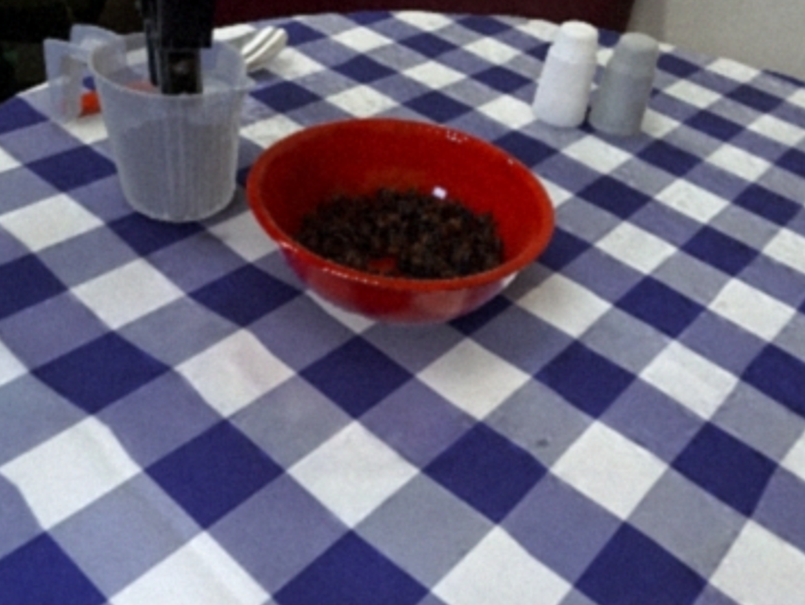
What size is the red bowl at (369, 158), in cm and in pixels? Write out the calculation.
True size ≈ 15.3 cm
Edges: (257, 221), (554, 221)
Size in the image = 554 - 257 = 297 px
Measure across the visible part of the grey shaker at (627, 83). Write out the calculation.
True size ≈ 7.6 cm
Edges: (611, 134), (644, 35)
Size in the image = sqrt((644 - 611)^2 + (134 - 35)^2) = 104 px
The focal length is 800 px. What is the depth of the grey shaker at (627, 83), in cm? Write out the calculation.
Distance = focal length * true size / size in the image = 800 * 7.6 / 104 = 58.5 cm
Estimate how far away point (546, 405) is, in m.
0.399
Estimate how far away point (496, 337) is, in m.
0.433
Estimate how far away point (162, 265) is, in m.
0.441
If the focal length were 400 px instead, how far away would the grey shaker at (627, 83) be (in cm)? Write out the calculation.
Distance = focal length * true size / size in the image = 400 * 7.6 / 104 = 29.2 cm
